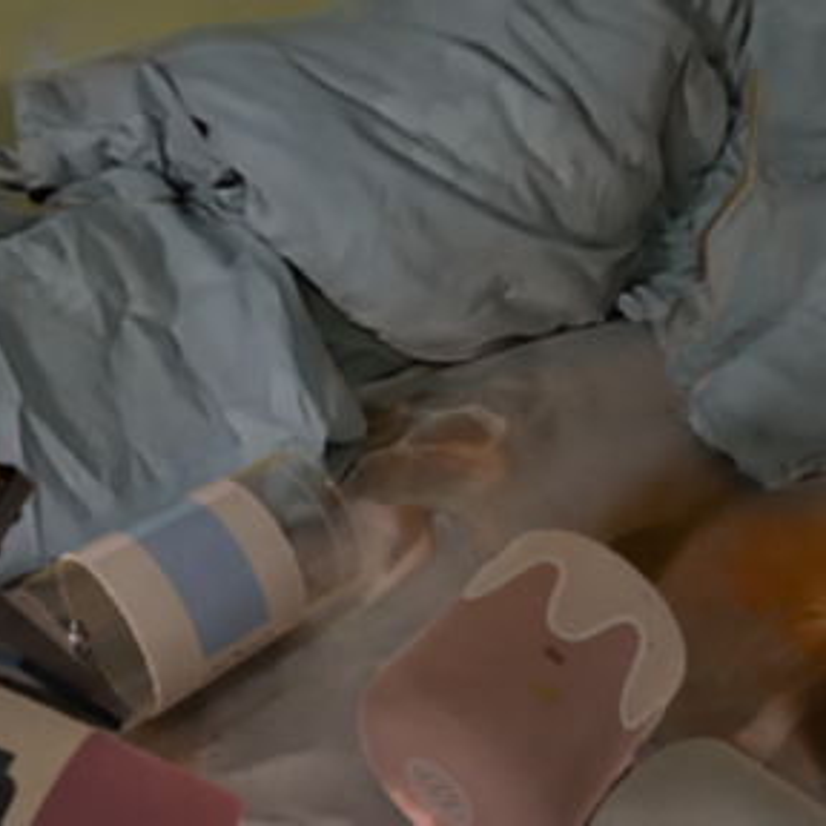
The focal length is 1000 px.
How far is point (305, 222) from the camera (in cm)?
59.2
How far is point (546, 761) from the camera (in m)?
0.30
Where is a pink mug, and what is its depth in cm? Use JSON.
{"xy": [554, 629], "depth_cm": 32.5}
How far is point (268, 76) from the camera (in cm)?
61.3
